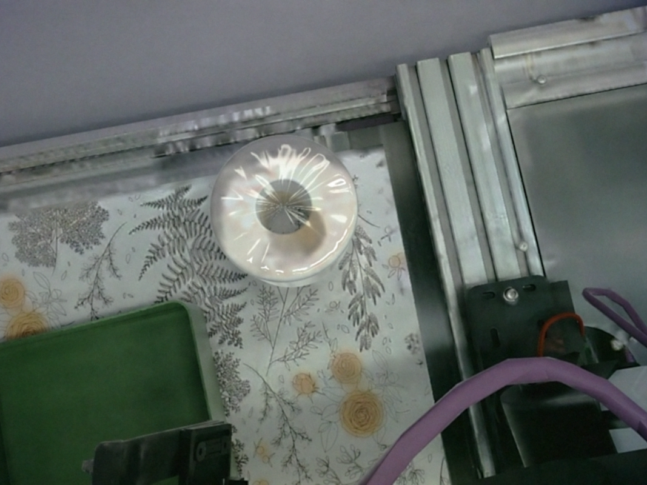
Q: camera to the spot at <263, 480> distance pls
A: approx. 46.2cm
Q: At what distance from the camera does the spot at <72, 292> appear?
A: approx. 48.0cm
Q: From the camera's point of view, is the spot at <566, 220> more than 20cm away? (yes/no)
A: yes
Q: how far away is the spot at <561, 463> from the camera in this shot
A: approx. 21.5cm
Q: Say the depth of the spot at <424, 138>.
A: approx. 50.2cm
